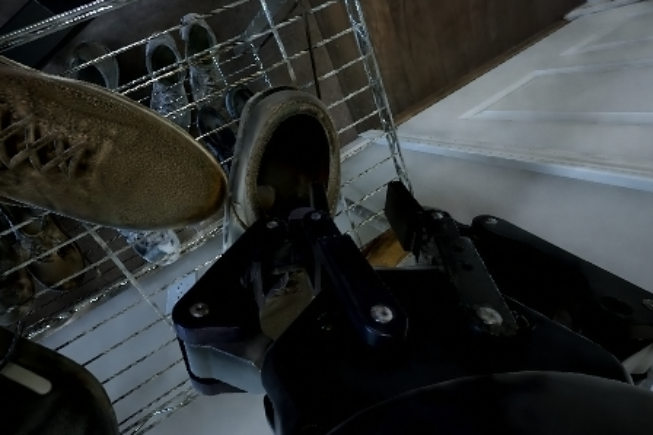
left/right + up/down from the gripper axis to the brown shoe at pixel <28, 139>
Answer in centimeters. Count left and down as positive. [18.3, -3.3]
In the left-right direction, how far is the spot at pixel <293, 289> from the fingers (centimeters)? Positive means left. 3.5
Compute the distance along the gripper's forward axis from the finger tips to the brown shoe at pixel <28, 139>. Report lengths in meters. 0.008
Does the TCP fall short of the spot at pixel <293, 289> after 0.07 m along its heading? No.
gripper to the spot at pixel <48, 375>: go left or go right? left
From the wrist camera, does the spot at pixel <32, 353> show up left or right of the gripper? left
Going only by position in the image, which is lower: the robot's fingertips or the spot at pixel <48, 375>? The spot at pixel <48, 375>.
